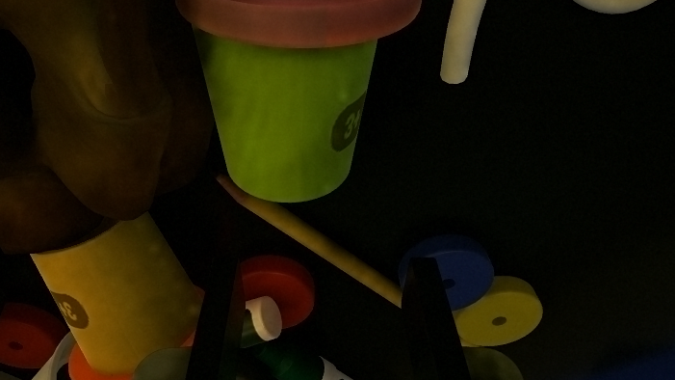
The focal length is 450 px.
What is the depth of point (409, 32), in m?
0.13
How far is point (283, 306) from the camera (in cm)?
18.8
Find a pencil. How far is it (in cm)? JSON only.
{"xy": [383, 285], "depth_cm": 18.7}
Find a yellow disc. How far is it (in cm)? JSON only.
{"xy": [508, 312], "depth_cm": 19.2}
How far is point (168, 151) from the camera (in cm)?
13.5
